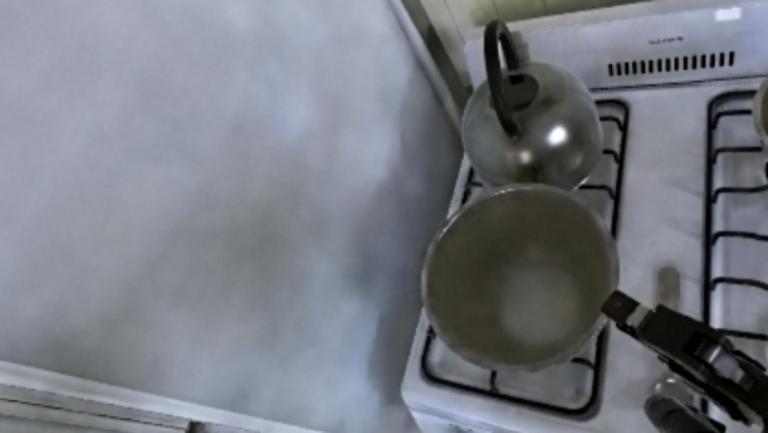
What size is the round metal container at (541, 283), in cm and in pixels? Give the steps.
Real span: about 21.3 cm
Opposite edges: (421, 277), (619, 277)
Span in pixels = 619 - 421 = 198 px
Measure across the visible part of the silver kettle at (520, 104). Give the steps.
Real span: about 16.5 cm
Opposite edges: (467, 103), (595, 106)
Span in pixels = sqrt((595 - 467)^2 + (106 - 103)^2) = 128 px
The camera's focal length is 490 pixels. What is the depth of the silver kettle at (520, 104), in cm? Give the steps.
Depth = focal length * real span / span in pixels = 490 * 16.5 / 128 = 63.2 cm
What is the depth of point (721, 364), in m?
0.28
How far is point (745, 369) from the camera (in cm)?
28.2
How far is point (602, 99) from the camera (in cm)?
75.6
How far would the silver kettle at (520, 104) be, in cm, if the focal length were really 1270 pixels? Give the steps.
Depth = focal length * real span / span in pixels = 1270 * 16.5 / 128 = 163.7 cm
